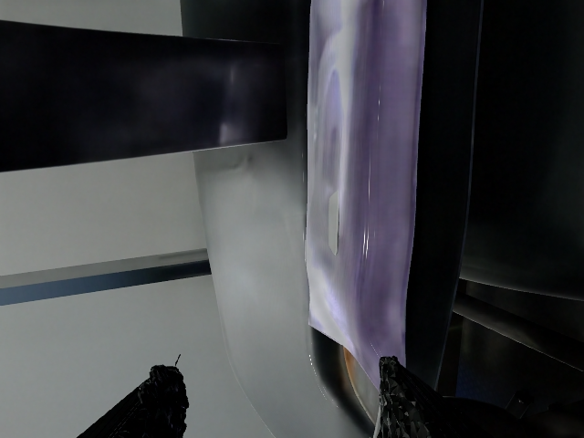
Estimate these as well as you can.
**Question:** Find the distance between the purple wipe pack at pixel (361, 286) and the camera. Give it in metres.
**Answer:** 0.179 m

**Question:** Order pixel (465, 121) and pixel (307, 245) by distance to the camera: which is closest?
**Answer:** pixel (465, 121)

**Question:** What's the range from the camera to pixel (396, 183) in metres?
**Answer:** 0.165 m

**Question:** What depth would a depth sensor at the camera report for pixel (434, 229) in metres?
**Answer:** 0.189 m

